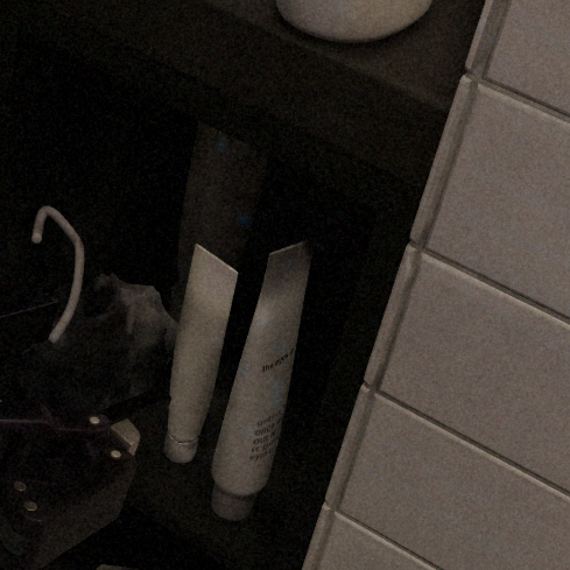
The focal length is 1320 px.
I'm wondering how far the surface at column 338, row 329 is from the thin white tube at column 250, row 475. -> I get 19.2 centimetres.
How far away from the viewer does the thin white tube at column 250, row 475 sit? -> 67.2 centimetres.
What's the difference between how far the surface at column 202, row 192 is and how far the surface at column 519, row 550 is from the camera? -> Roughly 19.7 centimetres farther from the camera.
Let me know the depth of the surface at column 381, row 125. -> It's about 52.0 centimetres away.
Find which of the surface at column 82, row 222 and the surface at column 441, row 170 lies farther from the camera. -> The surface at column 82, row 222 is the farther one.
From this vantage point, how far off is the surface at column 100, row 95? -> 69.7 centimetres, roughly.
